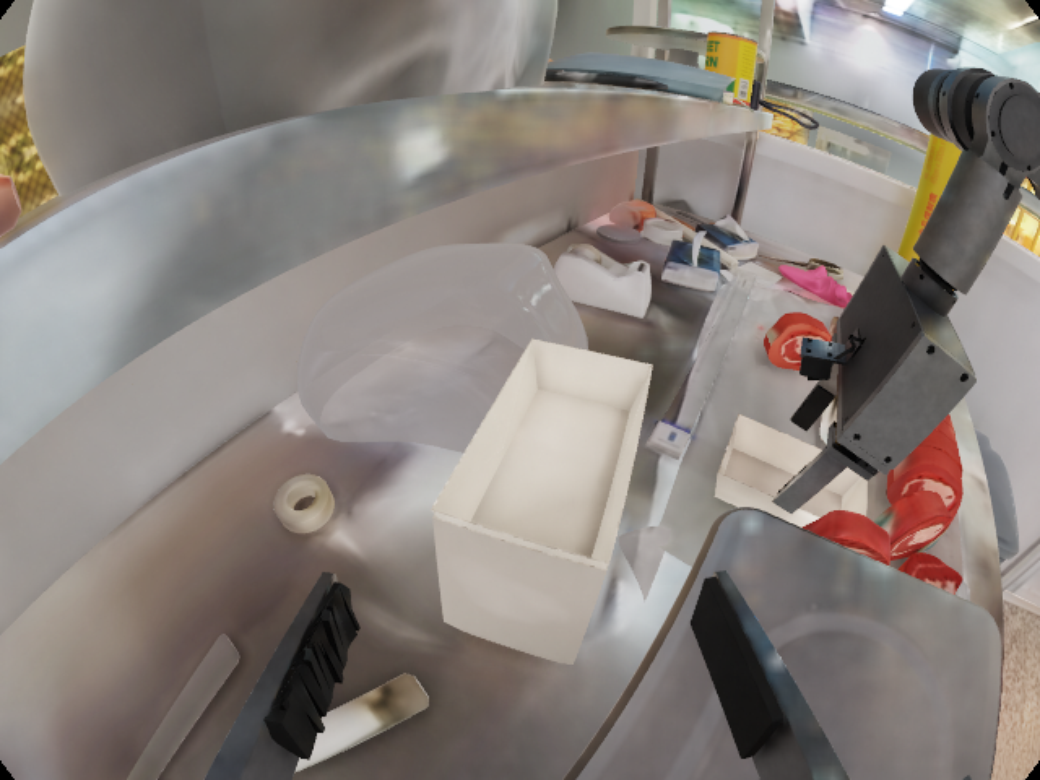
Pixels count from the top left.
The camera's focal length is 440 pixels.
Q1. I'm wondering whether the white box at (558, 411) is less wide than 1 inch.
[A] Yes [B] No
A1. B

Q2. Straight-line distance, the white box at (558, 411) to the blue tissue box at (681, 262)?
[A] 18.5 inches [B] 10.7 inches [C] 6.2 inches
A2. A

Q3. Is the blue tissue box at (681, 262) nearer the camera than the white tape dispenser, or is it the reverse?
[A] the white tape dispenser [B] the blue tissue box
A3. A

